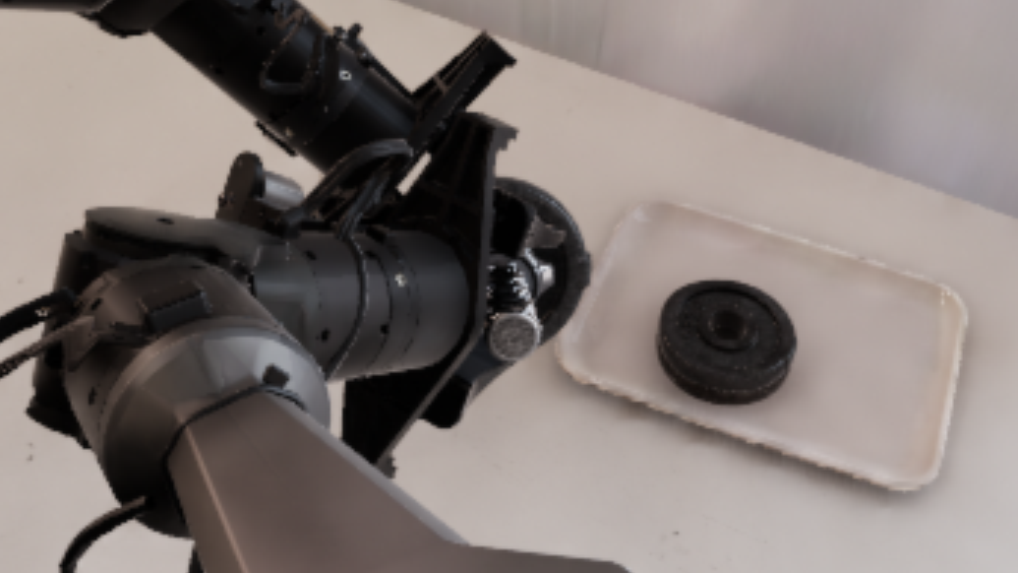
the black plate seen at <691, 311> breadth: 3.7 in
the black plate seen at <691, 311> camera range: 32.6 in
